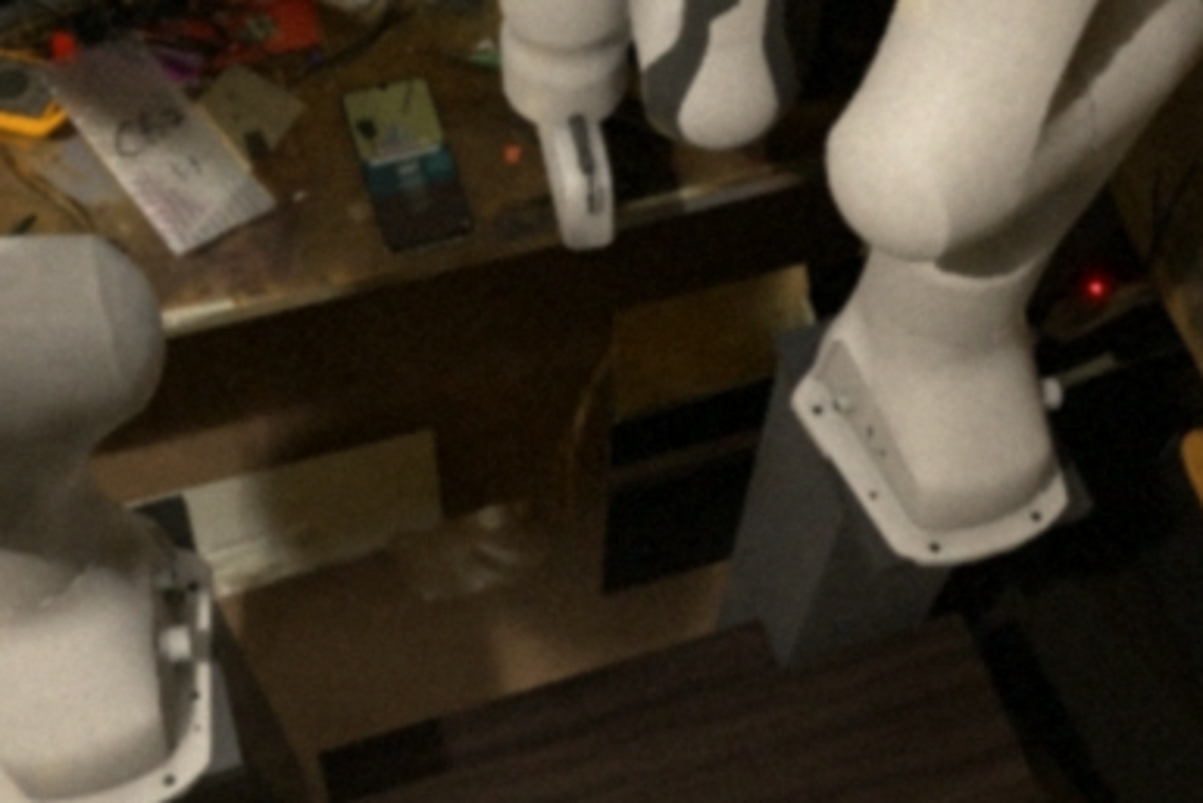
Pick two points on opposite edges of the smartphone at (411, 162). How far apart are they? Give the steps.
Actual size ≈ 7.3 cm
Opposite edges: (362, 179), (449, 150)
Size in the image = √((449 - 362)² + (179 - 150)²) = 92 px
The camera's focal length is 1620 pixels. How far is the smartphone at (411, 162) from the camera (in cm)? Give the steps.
Depth = focal length · actual size / size in the image = 1620 · 7.3 / 92 = 128.5 cm
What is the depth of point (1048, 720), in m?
1.81
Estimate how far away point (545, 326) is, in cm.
207.6
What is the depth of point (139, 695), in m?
1.01
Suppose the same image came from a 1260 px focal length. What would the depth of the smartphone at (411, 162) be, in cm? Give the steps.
Depth = focal length · actual size / size in the image = 1260 · 7.3 / 92 = 100.0 cm
